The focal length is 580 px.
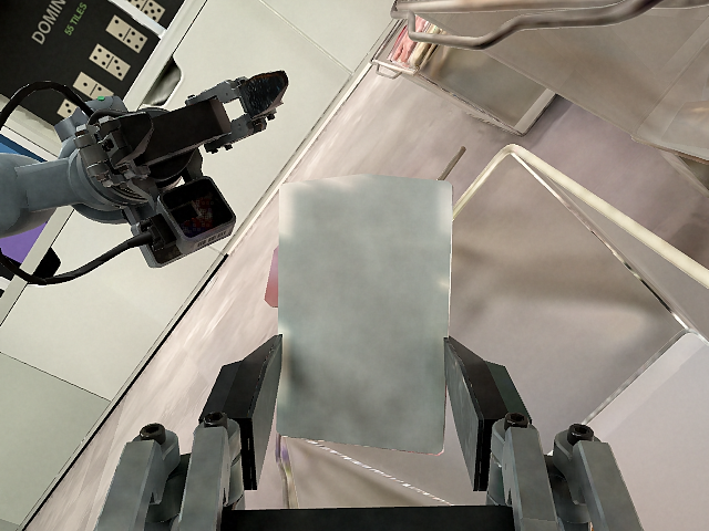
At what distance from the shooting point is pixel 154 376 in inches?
64.76

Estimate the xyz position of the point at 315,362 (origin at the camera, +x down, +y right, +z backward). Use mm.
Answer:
(31, -13, -189)

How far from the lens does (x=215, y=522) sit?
3.69 inches

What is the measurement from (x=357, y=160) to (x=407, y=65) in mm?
473

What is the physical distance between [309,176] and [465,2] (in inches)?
47.91

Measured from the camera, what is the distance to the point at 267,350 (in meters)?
0.17

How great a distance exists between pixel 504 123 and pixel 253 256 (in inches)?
35.38

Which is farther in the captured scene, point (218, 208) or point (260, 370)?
point (218, 208)

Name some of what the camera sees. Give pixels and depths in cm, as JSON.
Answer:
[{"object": "hair accessory packet", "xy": [334, 287], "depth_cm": 19.3}]

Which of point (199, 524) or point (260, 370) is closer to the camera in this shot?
point (199, 524)

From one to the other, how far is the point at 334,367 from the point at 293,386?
0.048ft

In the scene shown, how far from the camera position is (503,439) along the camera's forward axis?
126 millimetres

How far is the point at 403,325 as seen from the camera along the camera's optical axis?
19.0 centimetres

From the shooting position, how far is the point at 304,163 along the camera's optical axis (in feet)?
5.06

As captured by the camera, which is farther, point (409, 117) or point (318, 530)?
point (409, 117)

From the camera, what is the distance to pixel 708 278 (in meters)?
0.20

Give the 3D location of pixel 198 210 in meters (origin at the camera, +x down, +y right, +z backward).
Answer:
(-0.038, -0.108, -0.404)

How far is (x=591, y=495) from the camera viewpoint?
0.10m
